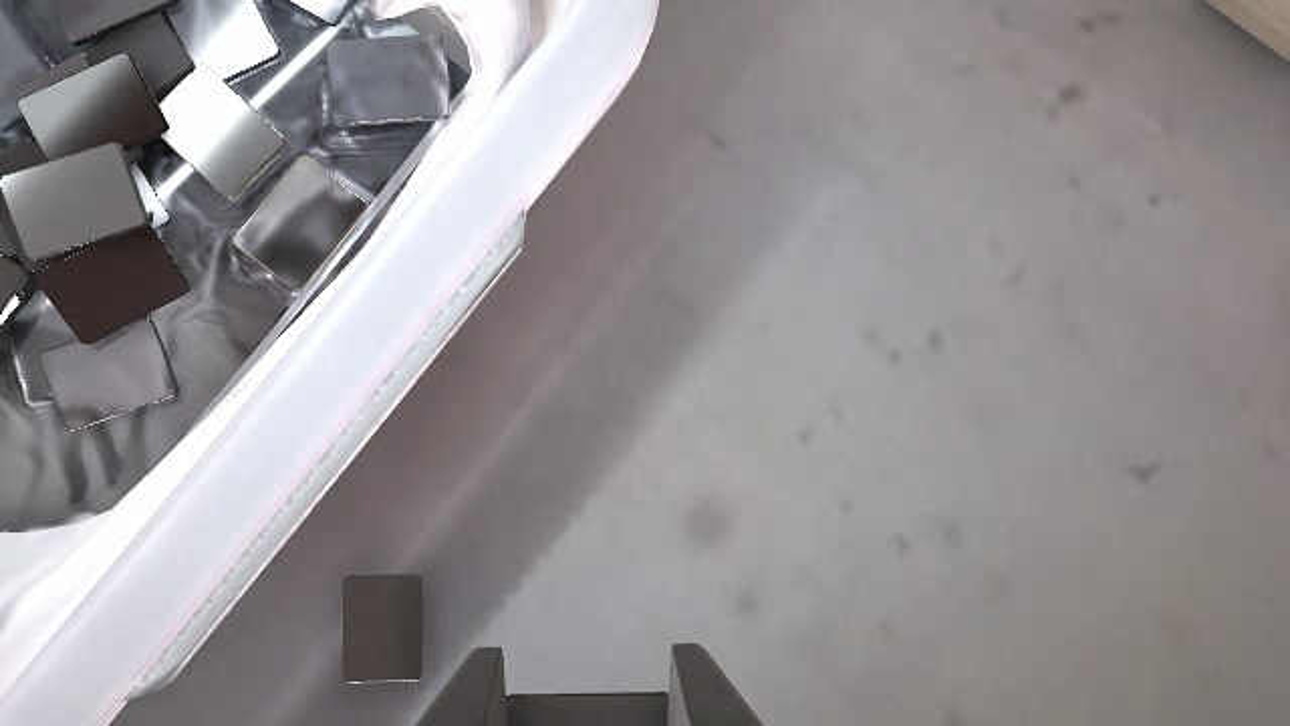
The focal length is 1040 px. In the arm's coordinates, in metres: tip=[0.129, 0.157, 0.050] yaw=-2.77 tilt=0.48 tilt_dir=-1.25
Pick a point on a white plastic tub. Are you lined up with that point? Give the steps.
White plastic tub: at (194, 585)
Spot straight below the gripper: (576, 560)
Gap right in the image ≈ -0.045 m
Gap up in the image ≈ 0.009 m, after correcting for the viewing angle (in raw pixels, the point is below the landing spot)
Image right, in the arm's axes = (cos(yaw), sin(yaw)) = (cos(-2.77), sin(-2.77)) = (-0.932, -0.363)
Image up, in the arm's axes = (-sin(yaw), cos(yaw)) = (0.363, -0.932)
Move = gap right × image right + gap up × image up = -0.045 × (-0.932, -0.363) + 0.009 × (0.363, -0.932) = (0.045, 0.008) m
Target = tip + move = (0.129, 0.157) + (0.045, 0.008) = (0.174, 0.165) m
Length of the move = √(0.045² + 0.008²) = 0.046 m
Lined up (within 0.02 m)? 0.046 ≥ 0.02, so no
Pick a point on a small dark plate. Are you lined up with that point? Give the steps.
Small dark plate: at (379, 634)
Spot straight below the gripper: (576, 560)
Gap right in the image ≈ -0.035 m
Gap up in the image ≈ -0.012 m
Image right, in the arm's axes = (cos(yaw), sin(yaw)) = (cos(-2.77), sin(-2.77)) = (-0.932, -0.363)
Image up, in the arm's axes = (-sin(yaw), cos(yaw)) = (0.363, -0.932)
Move = gap right × image right + gap up × image up = -0.035 × (-0.932, -0.363) + (-0.012) × (0.363, -0.932) = (0.028, 0.024) m
Target = tip + move = (0.129, 0.157) + (0.028, 0.024) = (0.157, 0.181) m
Length of the move = √(0.028² + 0.024²) = 0.037 m
Lined up (within 0.02 m)? 0.037 ≥ 0.02, so no
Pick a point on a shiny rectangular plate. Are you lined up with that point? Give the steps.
Shiny rectangular plate: at (275, 240)
Spot straight below the gripper: (576, 560)
Gap right in the image ≈ -0.049 m
Gap up in the image ≈ 0.054 m
Image right, in the arm's axes = (cos(yaw), sin(yaw)) = (cos(-2.77), sin(-2.77)) = (-0.932, -0.363)
Image up, in the arm's axes = (-sin(yaw), cos(yaw)) = (0.363, -0.932)
Move = gap right × image right + gap up × image up = -0.049 × (-0.932, -0.363) + 0.054 × (0.363, -0.932) = (0.065, -0.033) m
Target = tip + move = (0.129, 0.157) + (0.065, -0.033) = (0.194, 0.124) m
Length of the move = √(0.065² + (-0.033)²) = 0.073 m
Lined up (within 0.02 m)? 0.073 ≥ 0.02, so no
